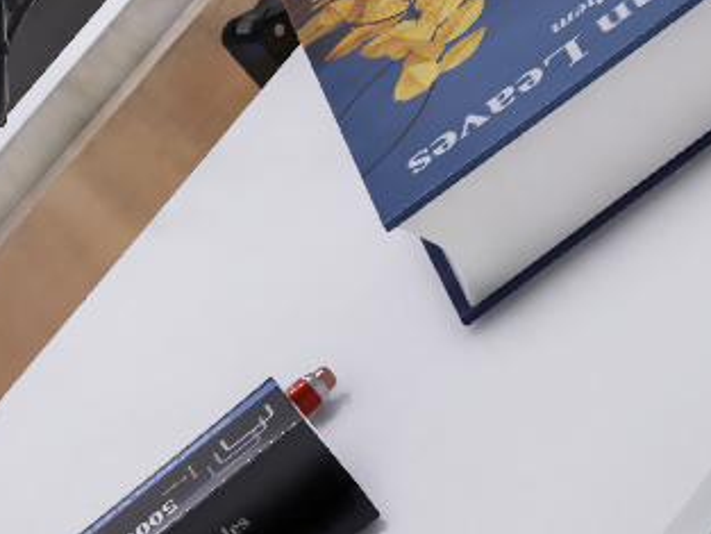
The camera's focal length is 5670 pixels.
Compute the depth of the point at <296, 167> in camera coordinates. around 1.99m
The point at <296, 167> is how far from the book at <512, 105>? around 0.20m
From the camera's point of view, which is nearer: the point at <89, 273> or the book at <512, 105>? the book at <512, 105>
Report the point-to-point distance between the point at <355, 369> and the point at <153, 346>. around 0.13m
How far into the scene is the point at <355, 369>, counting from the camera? around 1.84m
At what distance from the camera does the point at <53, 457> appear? around 1.93m
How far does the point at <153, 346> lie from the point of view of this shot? around 1.95m
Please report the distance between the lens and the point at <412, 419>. around 1.79m
